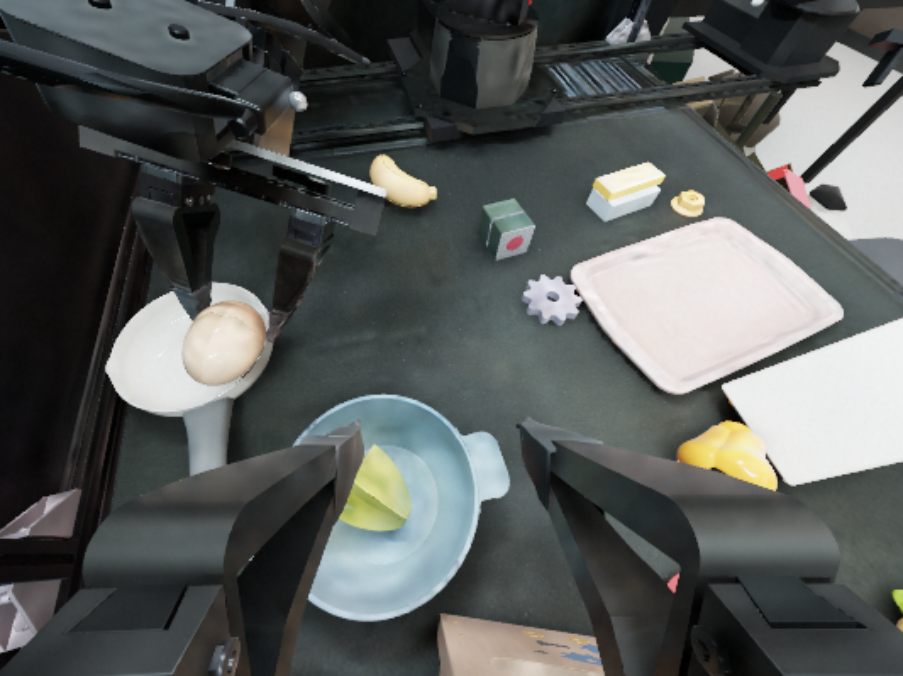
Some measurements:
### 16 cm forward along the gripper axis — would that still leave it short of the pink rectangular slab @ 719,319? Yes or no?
Yes.

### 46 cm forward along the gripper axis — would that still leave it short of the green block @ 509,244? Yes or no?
No.

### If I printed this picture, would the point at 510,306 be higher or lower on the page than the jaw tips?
Higher.

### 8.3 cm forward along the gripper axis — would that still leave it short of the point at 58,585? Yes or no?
No.

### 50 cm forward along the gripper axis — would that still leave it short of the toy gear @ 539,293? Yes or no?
No.

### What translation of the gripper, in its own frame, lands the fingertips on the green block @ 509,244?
7.7 cm to the right, then 6.2 cm up, then 24.5 cm forward.

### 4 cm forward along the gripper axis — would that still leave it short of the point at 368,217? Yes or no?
Yes.

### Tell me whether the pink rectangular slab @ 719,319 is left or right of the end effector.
right

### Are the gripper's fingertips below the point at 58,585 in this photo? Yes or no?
No.

